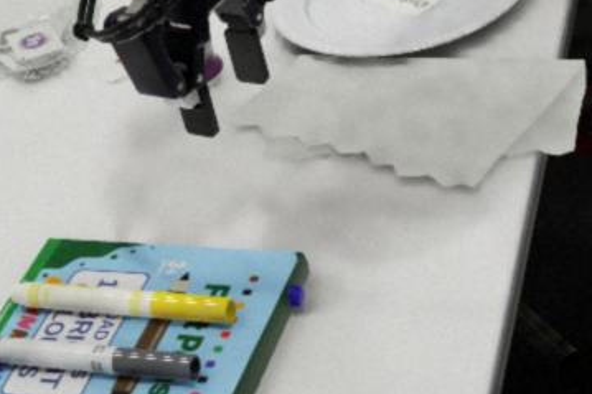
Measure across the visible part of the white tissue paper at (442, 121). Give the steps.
Physical span ~ 22.9 cm
Edges: (229, 118), (577, 123)
Apparent span = sqrt((577 - 229)**2 + (123 - 118)**2) = 348 px
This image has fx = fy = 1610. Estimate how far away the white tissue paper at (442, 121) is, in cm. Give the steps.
Distance = focal length * physical span / apparent span = 1610 * 22.9 / 348 = 105.9 cm
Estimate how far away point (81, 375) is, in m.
0.865
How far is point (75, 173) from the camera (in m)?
1.067
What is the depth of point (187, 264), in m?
0.926
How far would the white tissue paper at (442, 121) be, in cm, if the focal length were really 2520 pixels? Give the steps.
Distance = focal length * physical span / apparent span = 2520 * 22.9 / 348 = 165.8 cm
